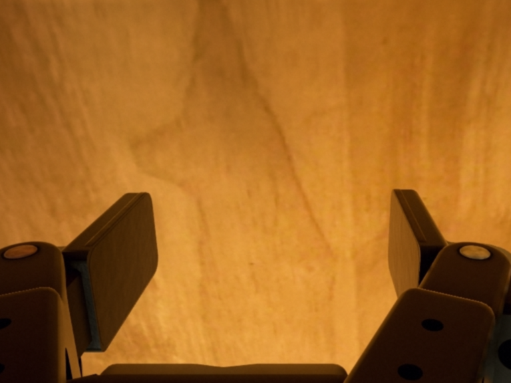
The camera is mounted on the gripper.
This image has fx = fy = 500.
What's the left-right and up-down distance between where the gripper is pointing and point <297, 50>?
0.2 inches to the right, 1.7 inches up
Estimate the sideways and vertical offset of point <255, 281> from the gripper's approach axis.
0.5 inches to the left, 1.7 inches down
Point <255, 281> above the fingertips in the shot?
no
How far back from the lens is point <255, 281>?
~7.6 inches
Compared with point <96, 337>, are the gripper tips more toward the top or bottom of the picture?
top
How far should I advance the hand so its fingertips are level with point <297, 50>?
~1.0 inches
